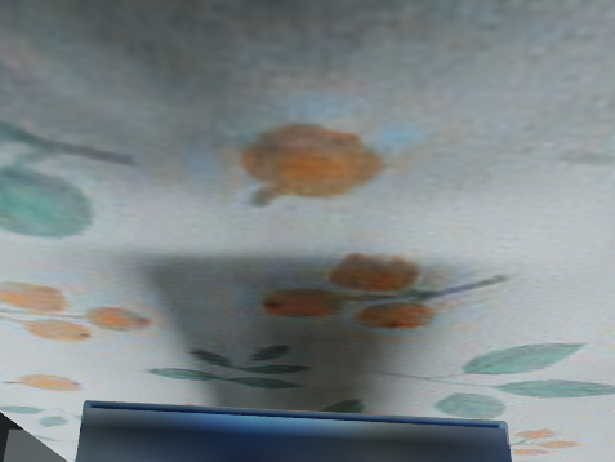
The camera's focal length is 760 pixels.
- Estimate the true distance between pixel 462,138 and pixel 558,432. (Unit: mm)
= 259
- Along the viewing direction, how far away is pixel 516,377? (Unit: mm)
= 264
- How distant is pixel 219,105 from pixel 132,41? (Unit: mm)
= 19
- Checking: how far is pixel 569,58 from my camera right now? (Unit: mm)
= 110
